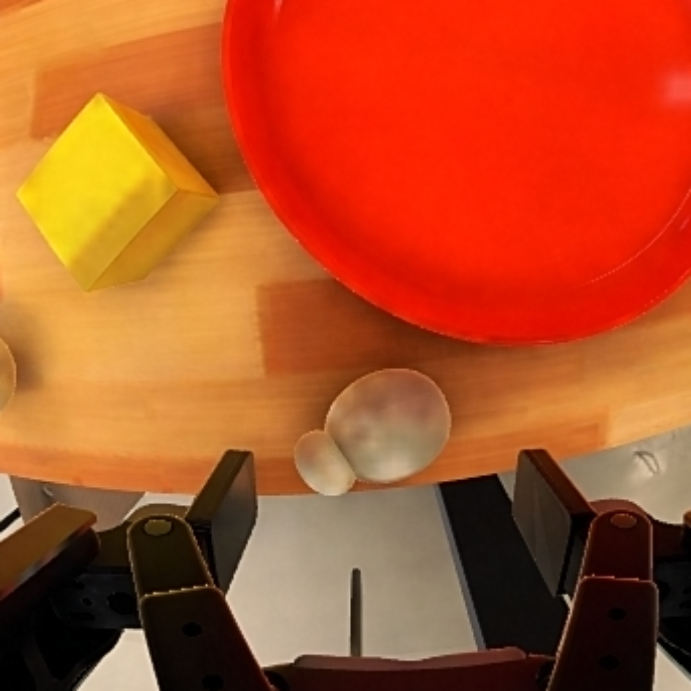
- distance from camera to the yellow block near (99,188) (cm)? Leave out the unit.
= 10.8
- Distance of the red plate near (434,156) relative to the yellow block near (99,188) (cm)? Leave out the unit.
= 9.7
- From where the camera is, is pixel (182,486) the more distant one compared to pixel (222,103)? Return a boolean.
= true
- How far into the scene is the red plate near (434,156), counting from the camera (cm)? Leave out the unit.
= 13.5
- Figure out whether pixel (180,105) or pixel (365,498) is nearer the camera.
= pixel (180,105)
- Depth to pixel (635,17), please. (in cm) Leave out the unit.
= 11.8
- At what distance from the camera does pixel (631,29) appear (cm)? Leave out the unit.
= 12.0
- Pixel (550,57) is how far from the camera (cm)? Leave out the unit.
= 12.5
